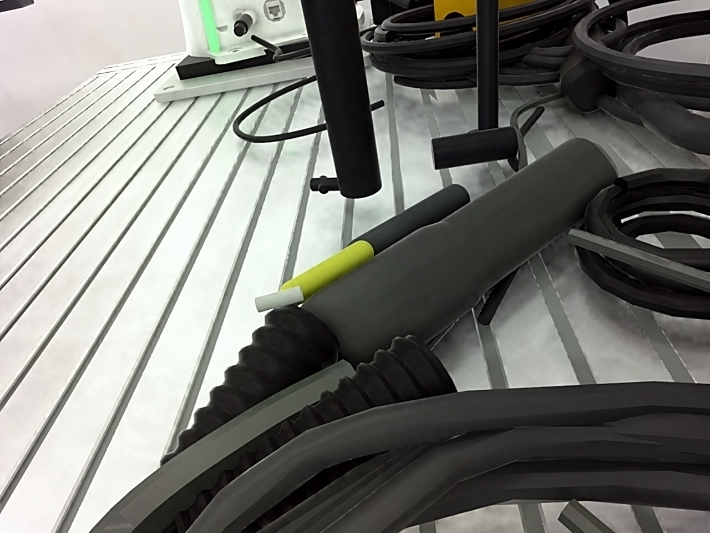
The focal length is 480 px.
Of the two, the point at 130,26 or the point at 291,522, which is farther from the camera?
the point at 130,26

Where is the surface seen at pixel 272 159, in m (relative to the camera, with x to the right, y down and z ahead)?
(-0.062, -0.081, 0.364)

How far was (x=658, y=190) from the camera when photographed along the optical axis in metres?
0.21

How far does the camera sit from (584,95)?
31.4 cm

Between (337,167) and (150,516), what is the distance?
0.19 metres

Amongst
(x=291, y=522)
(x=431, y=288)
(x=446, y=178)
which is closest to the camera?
(x=291, y=522)

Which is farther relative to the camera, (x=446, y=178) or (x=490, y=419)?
(x=446, y=178)

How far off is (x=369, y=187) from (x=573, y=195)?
0.10m

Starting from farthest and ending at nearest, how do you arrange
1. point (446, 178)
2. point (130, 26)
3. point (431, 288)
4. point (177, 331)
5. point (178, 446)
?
point (130, 26) → point (446, 178) → point (177, 331) → point (431, 288) → point (178, 446)

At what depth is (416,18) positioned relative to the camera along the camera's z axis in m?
0.48

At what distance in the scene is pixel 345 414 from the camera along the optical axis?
118mm

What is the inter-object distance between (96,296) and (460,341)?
0.19 meters

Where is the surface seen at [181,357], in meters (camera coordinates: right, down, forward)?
(-0.076, 0.040, 0.212)

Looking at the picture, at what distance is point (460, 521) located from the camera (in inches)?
5.47

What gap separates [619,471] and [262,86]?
0.50 m

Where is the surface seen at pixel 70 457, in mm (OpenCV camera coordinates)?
(-107, 71, 180)

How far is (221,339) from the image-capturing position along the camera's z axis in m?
0.22

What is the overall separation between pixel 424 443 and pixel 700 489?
5.9 centimetres

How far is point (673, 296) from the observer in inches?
6.47

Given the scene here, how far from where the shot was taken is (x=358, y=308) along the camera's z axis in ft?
0.52

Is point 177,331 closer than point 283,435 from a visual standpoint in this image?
No

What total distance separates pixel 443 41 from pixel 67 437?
338 millimetres

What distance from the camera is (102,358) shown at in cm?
22.0
